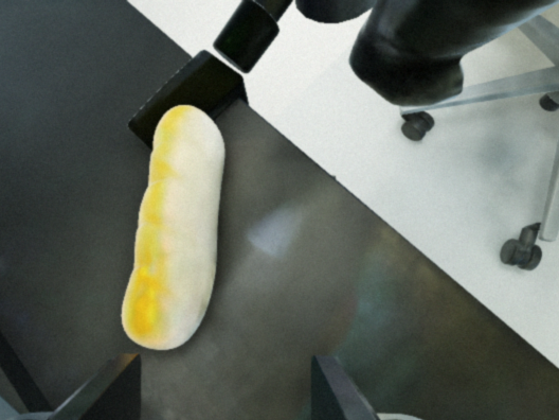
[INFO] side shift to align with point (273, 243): Right by 1.7 cm.
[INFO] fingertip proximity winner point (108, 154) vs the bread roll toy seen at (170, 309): The bread roll toy.
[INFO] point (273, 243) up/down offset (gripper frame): Up by 4.2 cm.
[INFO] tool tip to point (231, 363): 3.3 cm.
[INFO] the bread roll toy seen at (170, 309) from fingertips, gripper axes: Left by 2.1 cm; up by 1.9 cm; forward by 1.8 cm.
